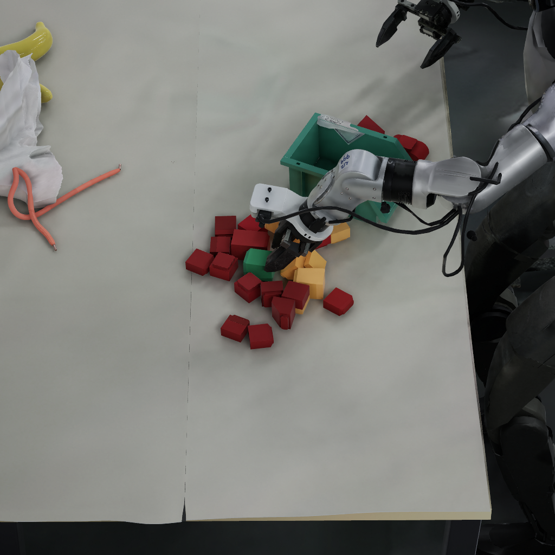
**Question:** What distance separates the orange cord located at column 50, row 239 from the camera?
A. 4.04 m
B. 2.82 m
**Answer:** B

**Question:** Find the depth of the red block located at column 245, row 291.
A. 1.39 m
B. 2.72 m
**Answer:** B

**Question:** distance from camera to the yellow block located at column 315, row 275?
A. 0.47 m
B. 0.84 m
C. 1.51 m
D. 2.72 m
**Answer:** D

**Question:** Does point column 142, row 250 fall at a range of less than 7 m from the camera?
A. No
B. Yes
**Answer:** B

**Question:** Give me the range from the camera to point column 305, row 147.
A. 0.76 m
B. 1.47 m
C. 5.58 m
D. 2.87 m
**Answer:** D

**Question:** Determine whether point column 34, row 25 or point column 465, row 528 is closer to the camera.
A. point column 465, row 528
B. point column 34, row 25
**Answer:** A

**Question:** Camera distance of point column 252, row 409?
A. 5.01 m
B. 2.59 m
**Answer:** B

**Question:** Distance of the yellow block located at column 315, row 275 relative to the red block located at column 245, row 291?
A. 0.06 m
B. 0.10 m
C. 0.03 m
**Answer:** B

